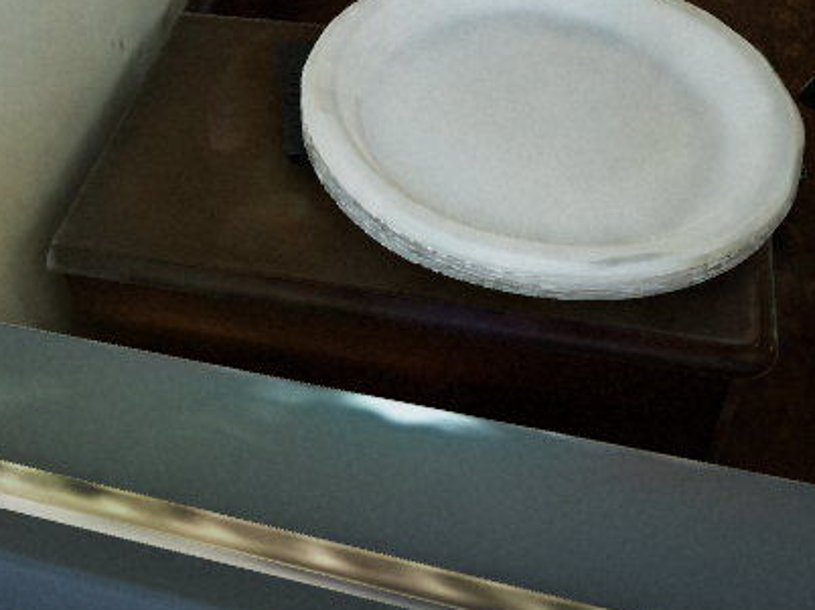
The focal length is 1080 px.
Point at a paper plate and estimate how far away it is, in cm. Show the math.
Location: (639, 108)
Edges: (302, 75), (802, 165)
Span in pixels = √((802 − 302)² + (165 − 75)²) = 508 px
Actual span ≈ 25.6 cm
Distance from the camera = focal length × actual span ÷ span in pixels = 1080 × 25.6 ÷ 508 = 54.4 cm
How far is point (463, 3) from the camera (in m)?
0.655
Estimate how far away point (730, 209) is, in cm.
51.0
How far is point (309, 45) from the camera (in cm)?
68.5
